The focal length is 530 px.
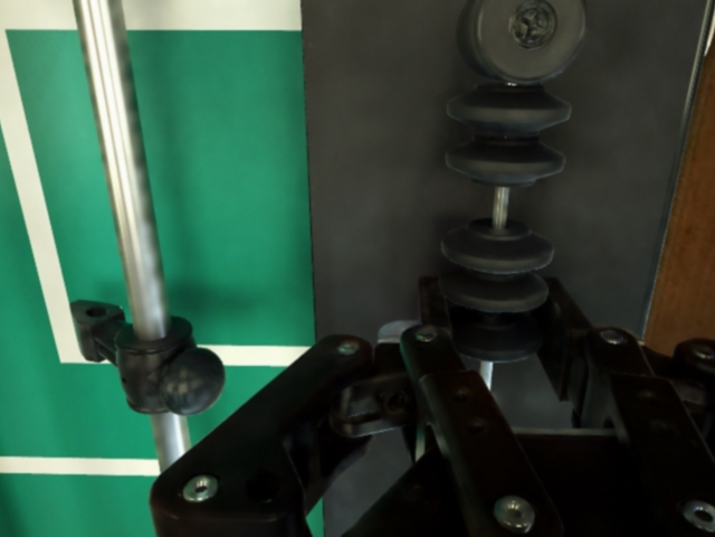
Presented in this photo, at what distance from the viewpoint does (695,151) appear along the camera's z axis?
983 millimetres

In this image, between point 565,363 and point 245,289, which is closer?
point 565,363

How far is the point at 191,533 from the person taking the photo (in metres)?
0.079

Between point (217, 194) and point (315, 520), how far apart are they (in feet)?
0.787

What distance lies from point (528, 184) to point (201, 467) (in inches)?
4.08

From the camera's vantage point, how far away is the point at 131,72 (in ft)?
0.652

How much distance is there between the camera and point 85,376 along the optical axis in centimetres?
34.2

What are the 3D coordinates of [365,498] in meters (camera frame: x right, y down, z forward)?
(0.003, 0.093, 0.216)

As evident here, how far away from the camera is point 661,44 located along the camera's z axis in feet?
0.486

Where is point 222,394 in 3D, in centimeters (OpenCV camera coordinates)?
(-8.6, 8.0, 34.2)

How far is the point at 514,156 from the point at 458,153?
1.5cm

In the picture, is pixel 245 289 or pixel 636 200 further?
pixel 245 289

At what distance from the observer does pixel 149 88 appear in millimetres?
274

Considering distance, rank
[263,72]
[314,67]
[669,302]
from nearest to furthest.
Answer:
[314,67] → [263,72] → [669,302]

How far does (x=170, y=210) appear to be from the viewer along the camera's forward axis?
0.298 m

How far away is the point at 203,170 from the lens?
0.288 metres

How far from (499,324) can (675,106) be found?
0.083 m
